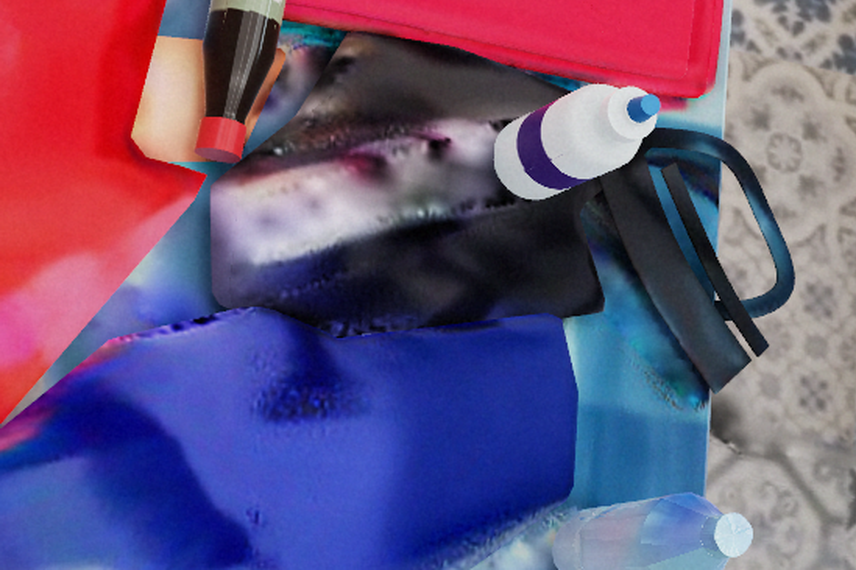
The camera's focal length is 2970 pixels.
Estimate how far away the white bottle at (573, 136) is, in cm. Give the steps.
Physical span ≈ 5.8 cm
Opposite edges: (557, 99), (591, 178)
Span in pixels = √((591 − 557)² + (178 − 99)²) = 86 px
Distance = focal length × physical span / span in pixels = 2970 × 5.8 / 86 = 200.3 cm
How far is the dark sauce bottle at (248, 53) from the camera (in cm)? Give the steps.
Physical span ≈ 4.9 cm
Opposite edges: (202, 45), (274, 59)
Span in pixels = √((274 − 202)² + (59 − 45)²) = 73 px
Distance = focal length × physical span / span in pixels = 2970 × 4.9 / 73 = 199.4 cm
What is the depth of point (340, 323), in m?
2.005
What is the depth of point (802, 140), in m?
3.047
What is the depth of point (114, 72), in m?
1.967
